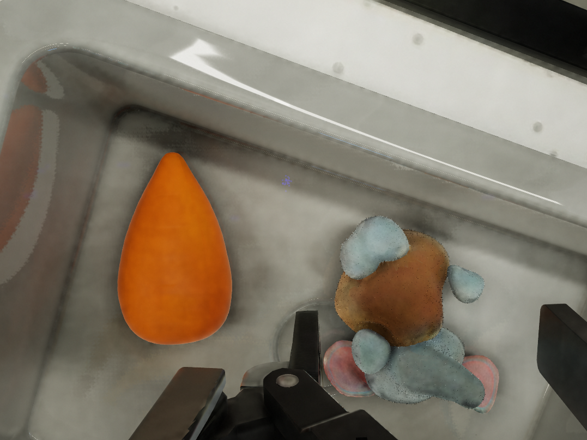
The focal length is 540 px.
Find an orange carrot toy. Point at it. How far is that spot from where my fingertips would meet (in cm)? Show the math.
Where the fingertips would meet: at (423, 324), depth ≈ 16.6 cm
Orange carrot toy: at (187, 266), depth ≈ 18.3 cm
Forward = object depth - fingertip depth = 18.3 - 16.6 = 1.7 cm
Right of the fingertips ≈ -7.6 cm
Down from the fingertips ≈ -1.7 cm
Straight-line distance = sqrt(forward^2 + right^2 + down^2) = sqrt(1.7^2 + (-7.6)^2 + (-1.7)^2) = 8.0 cm
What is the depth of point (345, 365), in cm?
21.7
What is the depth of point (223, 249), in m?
0.197
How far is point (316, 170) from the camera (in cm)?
21.0
